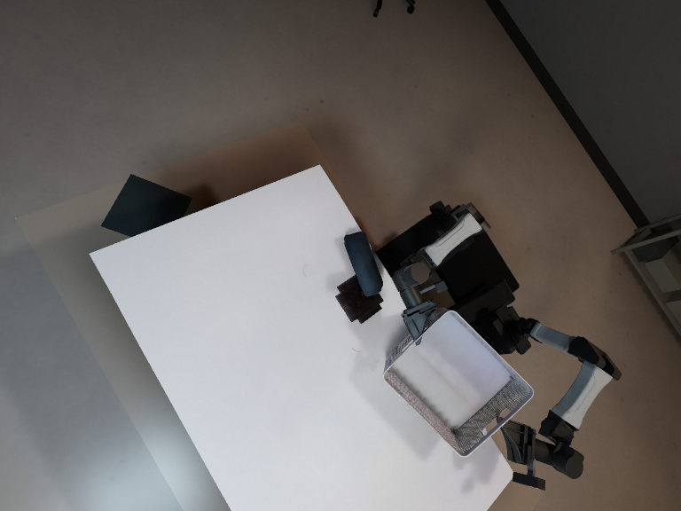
Q: Tell me how far into the scene the container seen at (426, 373) sits, measured from the camera. Use centimetres. Format: JSON
A: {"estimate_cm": 117}
Q: Tell me how far into the scene the dark pencil case seen at (363, 266) sits, measured from the camera. Use centimetres. Format: JSON
A: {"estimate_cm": 122}
Q: Tell me how far into the scene pixel (283, 115) sits, measured from the camera. Use centimetres. Format: JSON
A: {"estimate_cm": 227}
Q: Tell me how far into the scene pixel (199, 192) sits, measured from the camera. Use centimetres. Format: JSON
A: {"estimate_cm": 194}
